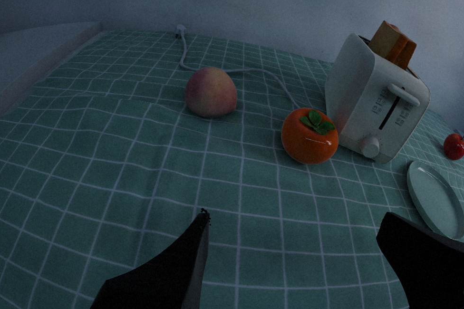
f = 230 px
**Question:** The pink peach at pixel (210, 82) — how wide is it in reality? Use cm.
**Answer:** 7.3

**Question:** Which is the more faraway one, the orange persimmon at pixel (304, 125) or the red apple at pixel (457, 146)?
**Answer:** red apple

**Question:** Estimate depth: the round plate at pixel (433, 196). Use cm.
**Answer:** 31.8

